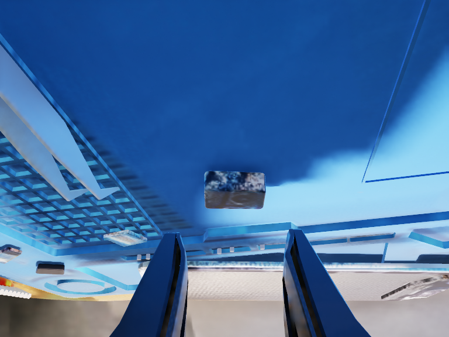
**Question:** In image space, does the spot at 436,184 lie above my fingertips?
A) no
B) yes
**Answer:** B

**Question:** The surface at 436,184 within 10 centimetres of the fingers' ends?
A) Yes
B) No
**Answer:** A

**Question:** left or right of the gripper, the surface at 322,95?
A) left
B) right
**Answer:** B

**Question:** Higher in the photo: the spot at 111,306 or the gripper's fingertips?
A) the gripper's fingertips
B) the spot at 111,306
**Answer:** A

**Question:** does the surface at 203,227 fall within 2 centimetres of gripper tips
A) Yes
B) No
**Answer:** B

